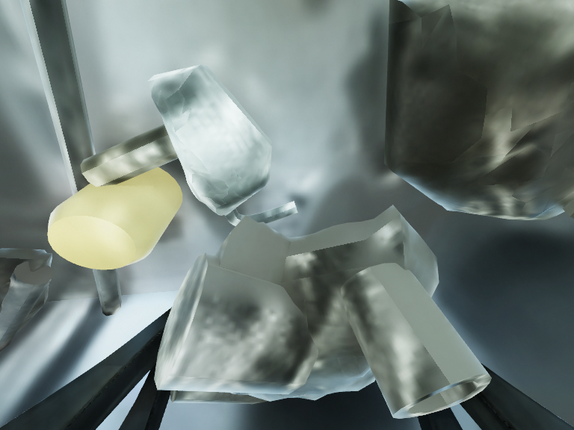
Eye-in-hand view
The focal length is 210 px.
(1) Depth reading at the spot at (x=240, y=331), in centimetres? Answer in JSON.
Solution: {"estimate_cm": 5.0}
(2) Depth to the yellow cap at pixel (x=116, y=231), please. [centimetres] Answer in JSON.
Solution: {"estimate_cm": 6.2}
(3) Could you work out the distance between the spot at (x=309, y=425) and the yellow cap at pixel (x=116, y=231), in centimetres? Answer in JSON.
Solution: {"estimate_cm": 10.4}
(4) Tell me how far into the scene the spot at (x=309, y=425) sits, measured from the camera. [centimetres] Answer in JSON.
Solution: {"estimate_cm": 8.7}
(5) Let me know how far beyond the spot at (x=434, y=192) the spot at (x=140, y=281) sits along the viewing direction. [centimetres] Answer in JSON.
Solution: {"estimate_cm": 4.9}
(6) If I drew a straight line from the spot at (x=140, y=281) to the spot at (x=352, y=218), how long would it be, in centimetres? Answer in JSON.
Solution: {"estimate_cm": 11.9}
